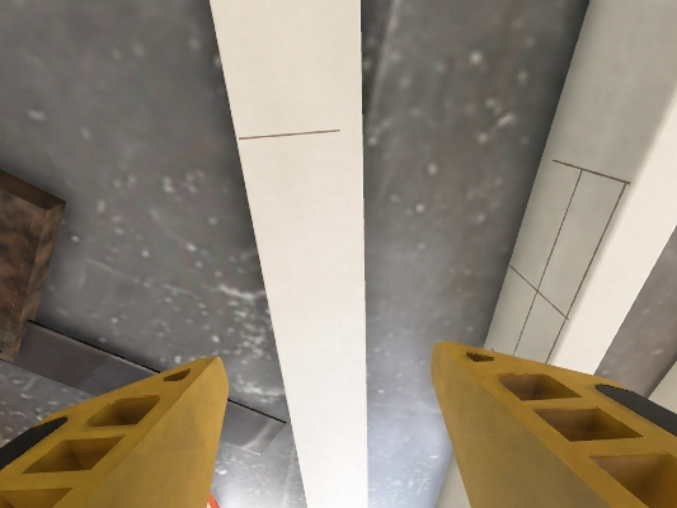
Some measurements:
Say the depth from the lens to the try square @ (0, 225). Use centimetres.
Roughly 11.4 centimetres
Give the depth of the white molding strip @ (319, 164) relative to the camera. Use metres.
Roughly 0.102 metres
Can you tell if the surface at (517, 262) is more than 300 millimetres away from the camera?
No
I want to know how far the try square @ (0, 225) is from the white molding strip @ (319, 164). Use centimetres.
Roughly 12.7 centimetres
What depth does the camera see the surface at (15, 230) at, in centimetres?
Roughly 11.5 centimetres
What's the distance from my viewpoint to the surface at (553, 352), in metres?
Roughly 0.120 metres
